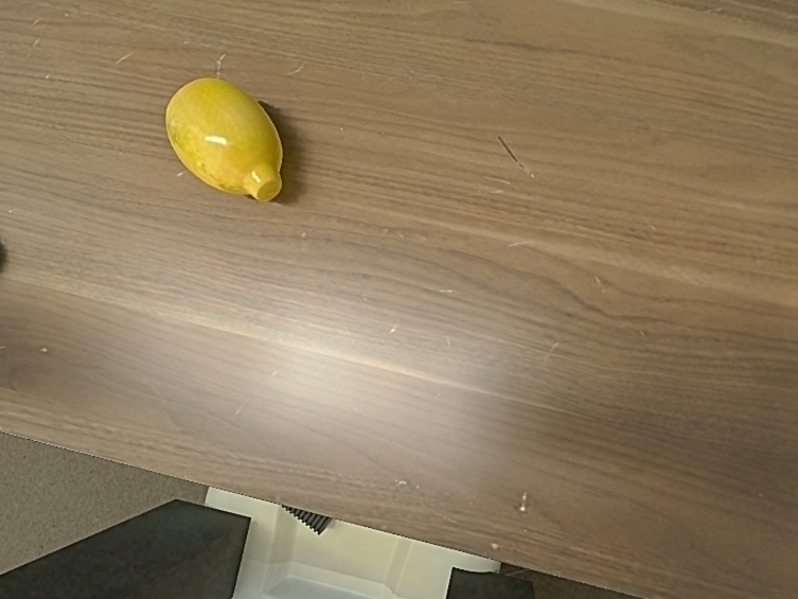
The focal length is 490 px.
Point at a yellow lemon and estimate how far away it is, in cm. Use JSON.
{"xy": [233, 145], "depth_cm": 29.9}
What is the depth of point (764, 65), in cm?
33.8
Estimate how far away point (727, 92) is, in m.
0.34
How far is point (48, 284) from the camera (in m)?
0.36
